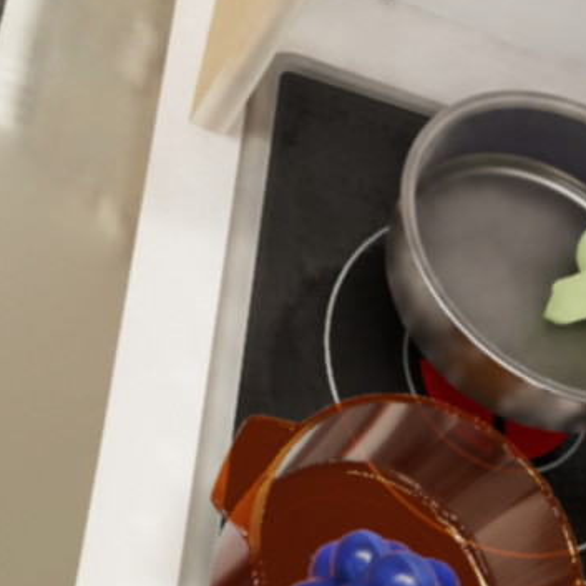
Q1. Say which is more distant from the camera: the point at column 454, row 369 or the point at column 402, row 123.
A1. The point at column 402, row 123

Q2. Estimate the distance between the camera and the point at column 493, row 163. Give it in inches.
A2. 17.2 inches

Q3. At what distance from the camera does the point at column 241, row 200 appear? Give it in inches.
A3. 16.8 inches

